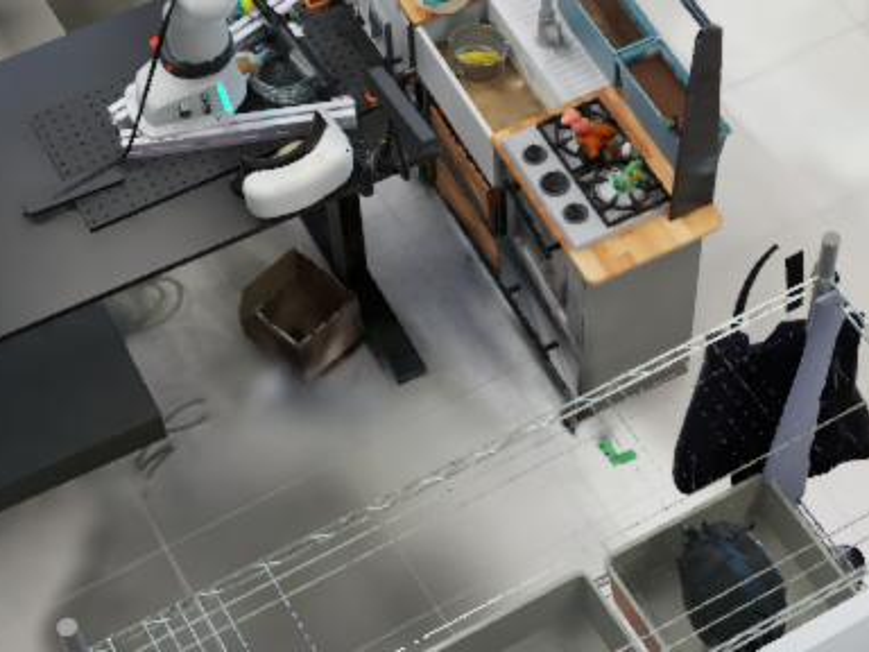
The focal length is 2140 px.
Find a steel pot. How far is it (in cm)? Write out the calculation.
Pixel: (494, 39)
Endpoints: (448, 52), (506, 52)
Apparent size = 506 - 448 = 58 px
Real size ~ 11.9 cm
Depth = focal length * real size / apparent size = 2140 * 11.9 / 58 = 439.1 cm
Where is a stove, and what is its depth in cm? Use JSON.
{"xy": [564, 189], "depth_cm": 402.4}
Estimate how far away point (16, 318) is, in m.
3.761
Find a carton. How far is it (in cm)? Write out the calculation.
Pixel: (302, 322)
Endpoints: (263, 271), (337, 356)
Apparent size = sqrt((337 - 263)**2 + (356 - 271)**2) = 113 px
Real size ~ 23.7 cm
Depth = focal length * real size / apparent size = 2140 * 23.7 / 113 = 448.8 cm
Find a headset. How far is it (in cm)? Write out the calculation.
Pixel: (272, 191)
Endpoints: (247, 199), (345, 135)
Apparent size = sqrt((345 - 247)**2 + (199 - 135)**2) = 117 px
Real size ~ 21.4 cm
Depth = focal length * real size / apparent size = 2140 * 21.4 / 117 = 391.4 cm
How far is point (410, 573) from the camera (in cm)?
425.0
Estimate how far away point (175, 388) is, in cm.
452.0
